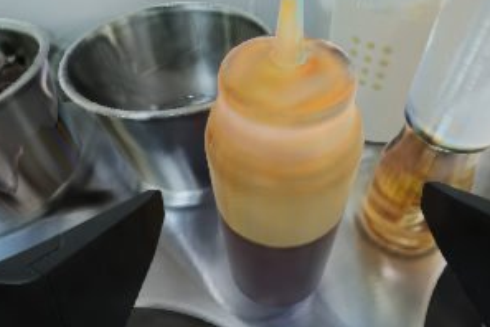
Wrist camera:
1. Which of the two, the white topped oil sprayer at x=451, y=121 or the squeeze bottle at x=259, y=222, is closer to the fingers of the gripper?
The squeeze bottle.
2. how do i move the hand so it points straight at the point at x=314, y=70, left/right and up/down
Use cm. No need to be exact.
Right 1 cm, then up 4 cm.
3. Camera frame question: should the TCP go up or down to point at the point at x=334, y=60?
Up.
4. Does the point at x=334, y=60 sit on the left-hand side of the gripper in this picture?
No.
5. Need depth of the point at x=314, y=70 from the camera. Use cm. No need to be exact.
Approx. 12 cm.
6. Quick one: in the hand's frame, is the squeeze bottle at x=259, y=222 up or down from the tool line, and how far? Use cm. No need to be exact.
Down 2 cm.
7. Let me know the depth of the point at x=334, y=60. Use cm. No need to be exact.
Approx. 12 cm.
